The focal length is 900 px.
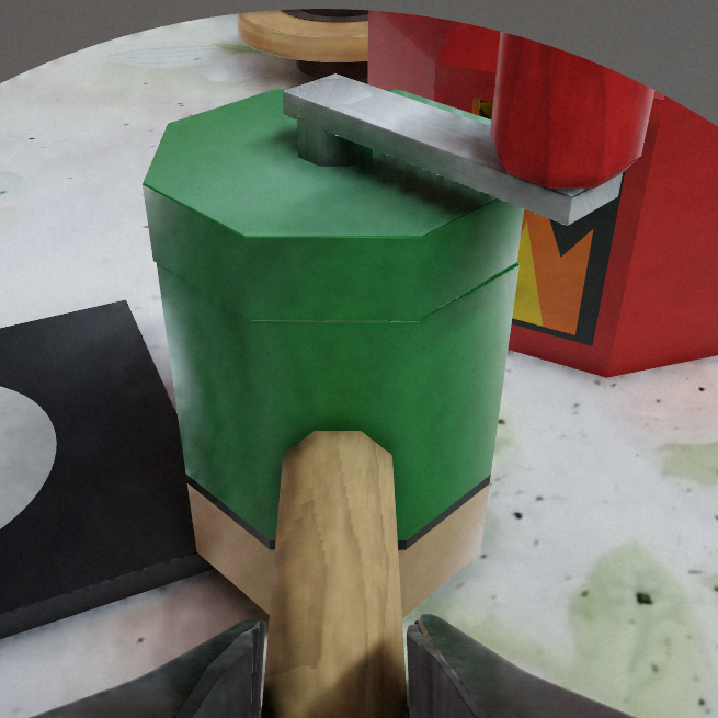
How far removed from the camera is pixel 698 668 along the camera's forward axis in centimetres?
17.3

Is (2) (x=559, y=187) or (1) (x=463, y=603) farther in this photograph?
(1) (x=463, y=603)

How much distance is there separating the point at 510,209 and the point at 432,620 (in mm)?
65

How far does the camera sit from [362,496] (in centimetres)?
13.3

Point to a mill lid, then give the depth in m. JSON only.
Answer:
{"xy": [259, 178], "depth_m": 0.140}

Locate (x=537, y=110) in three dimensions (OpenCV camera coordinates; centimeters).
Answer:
(2.1, -2.9, 10.7)

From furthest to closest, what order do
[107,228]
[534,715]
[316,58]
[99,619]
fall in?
[316,58] → [107,228] → [99,619] → [534,715]

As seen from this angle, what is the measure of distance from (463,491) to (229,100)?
299 millimetres

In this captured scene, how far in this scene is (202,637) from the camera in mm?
179

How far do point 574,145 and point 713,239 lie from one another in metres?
0.136

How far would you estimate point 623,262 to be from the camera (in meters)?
0.226

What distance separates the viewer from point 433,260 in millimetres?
130

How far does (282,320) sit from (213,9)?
0.117 m

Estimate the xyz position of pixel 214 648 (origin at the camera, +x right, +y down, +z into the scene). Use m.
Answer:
(-0.015, 0.030, 0.091)

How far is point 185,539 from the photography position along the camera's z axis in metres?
0.190

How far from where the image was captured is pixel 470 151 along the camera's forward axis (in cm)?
12.4

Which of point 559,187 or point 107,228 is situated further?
point 107,228

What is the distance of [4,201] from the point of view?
1.106 feet
